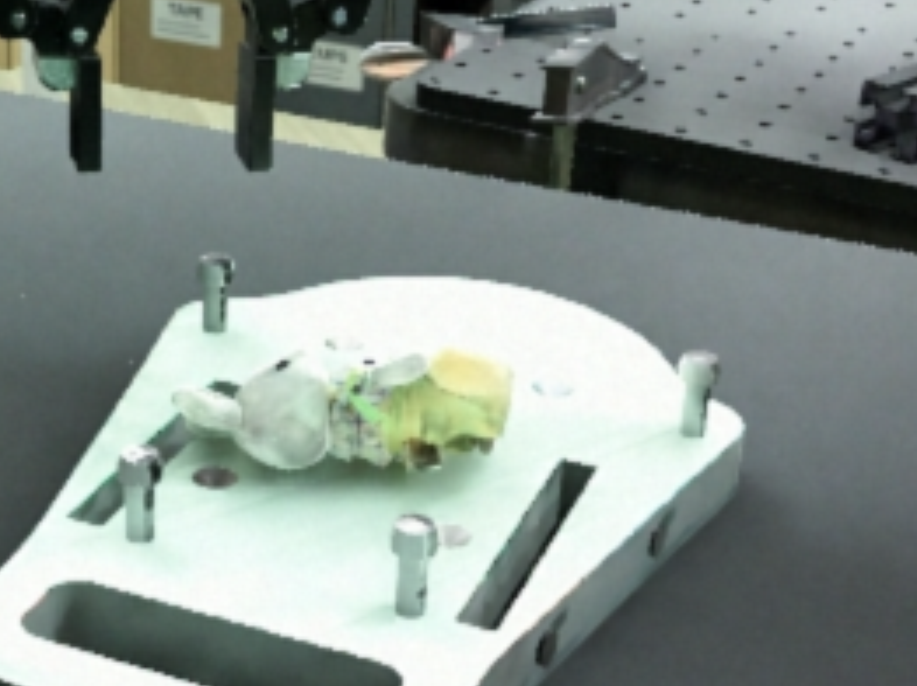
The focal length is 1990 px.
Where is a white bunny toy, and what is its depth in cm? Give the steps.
Pixel: (428, 386)
Endpoints: (182, 415), (510, 407)
Size in pixels = √((510 - 182)² + (415 - 407)²) = 328 px
True size ≈ 9.1 cm
Depth = focal length · true size / size in pixels = 1990 · 9.1 / 328 = 55.2 cm
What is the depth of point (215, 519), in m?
0.544
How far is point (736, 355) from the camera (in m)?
0.698
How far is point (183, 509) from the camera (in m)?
0.549
